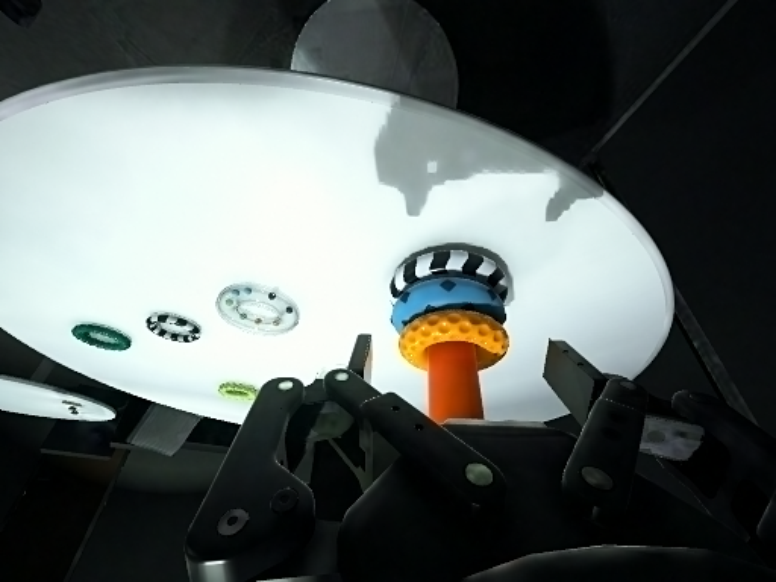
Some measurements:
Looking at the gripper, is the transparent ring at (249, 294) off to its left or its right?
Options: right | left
left
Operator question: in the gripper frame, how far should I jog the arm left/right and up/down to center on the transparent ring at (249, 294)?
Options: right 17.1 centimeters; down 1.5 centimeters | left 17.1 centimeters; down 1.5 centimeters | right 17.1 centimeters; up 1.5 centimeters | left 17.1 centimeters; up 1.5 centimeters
left 17.1 centimeters; down 1.5 centimeters
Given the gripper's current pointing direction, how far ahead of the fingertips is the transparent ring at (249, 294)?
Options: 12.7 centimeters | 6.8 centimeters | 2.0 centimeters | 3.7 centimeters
12.7 centimeters
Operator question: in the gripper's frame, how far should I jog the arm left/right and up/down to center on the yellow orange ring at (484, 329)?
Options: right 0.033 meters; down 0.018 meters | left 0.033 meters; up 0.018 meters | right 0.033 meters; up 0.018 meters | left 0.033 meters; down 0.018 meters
right 0.033 meters; down 0.018 meters
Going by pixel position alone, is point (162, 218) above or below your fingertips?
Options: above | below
above
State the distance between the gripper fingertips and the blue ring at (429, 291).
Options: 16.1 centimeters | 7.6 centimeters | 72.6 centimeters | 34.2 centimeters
7.6 centimeters
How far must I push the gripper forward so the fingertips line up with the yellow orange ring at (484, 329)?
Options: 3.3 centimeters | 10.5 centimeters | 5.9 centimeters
5.9 centimeters
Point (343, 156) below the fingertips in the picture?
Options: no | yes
no
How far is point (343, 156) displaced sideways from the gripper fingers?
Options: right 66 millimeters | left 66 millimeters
left 66 millimeters
